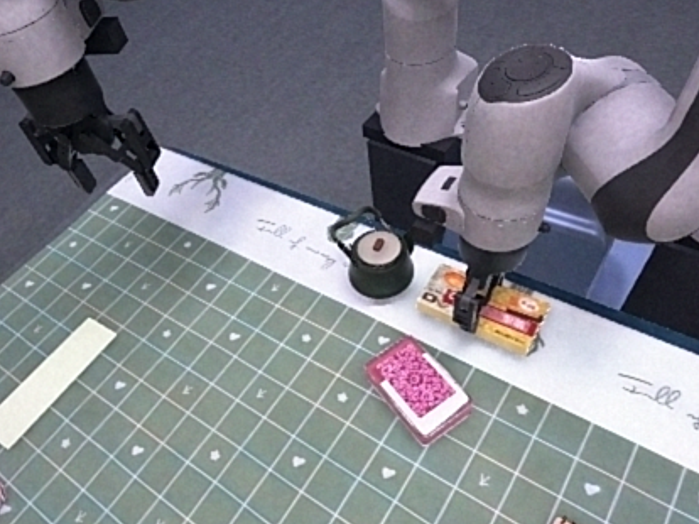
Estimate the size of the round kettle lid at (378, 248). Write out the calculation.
Physical span ≈ 5.7 cm
Edge pixels: (358, 248), (399, 248)
Apparent span = 399 − 358 = 41 px
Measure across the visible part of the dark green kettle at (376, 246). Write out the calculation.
Physical span ≈ 13.8 cm
Edge pixels: (360, 208), (397, 295)
Apparent span = √((397 − 360)² + (295 − 208)²) = 95 px
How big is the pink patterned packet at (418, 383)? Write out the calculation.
Physical span ≈ 8.7 cm
Edge pixels: (393, 353), (437, 405)
Apparent span = √((437 − 393)² + (405 − 353)²) = 68 px
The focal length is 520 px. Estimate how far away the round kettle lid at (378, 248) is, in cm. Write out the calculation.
Depth = focal length × physical span / apparent span = 520 × 5.7 / 41 = 72.3 cm
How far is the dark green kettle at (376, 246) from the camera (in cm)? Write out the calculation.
Depth = focal length × physical span / apparent span = 520 × 13.8 / 95 = 75.5 cm
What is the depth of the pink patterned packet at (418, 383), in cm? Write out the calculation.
Depth = focal length × physical span / apparent span = 520 × 8.7 / 68 = 66.5 cm
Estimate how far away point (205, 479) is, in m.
0.646
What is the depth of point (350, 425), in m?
0.657
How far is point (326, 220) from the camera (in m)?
0.865
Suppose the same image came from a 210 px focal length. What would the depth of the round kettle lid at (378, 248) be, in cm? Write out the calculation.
Depth = focal length × physical span / apparent span = 210 × 5.7 / 41 = 29.2 cm
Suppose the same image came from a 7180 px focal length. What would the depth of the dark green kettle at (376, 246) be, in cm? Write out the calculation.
Depth = focal length × physical span / apparent span = 7180 × 13.8 / 95 = 1043.0 cm
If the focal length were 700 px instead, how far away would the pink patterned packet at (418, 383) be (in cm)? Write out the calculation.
Depth = focal length × physical span / apparent span = 700 × 8.7 / 68 = 89.6 cm
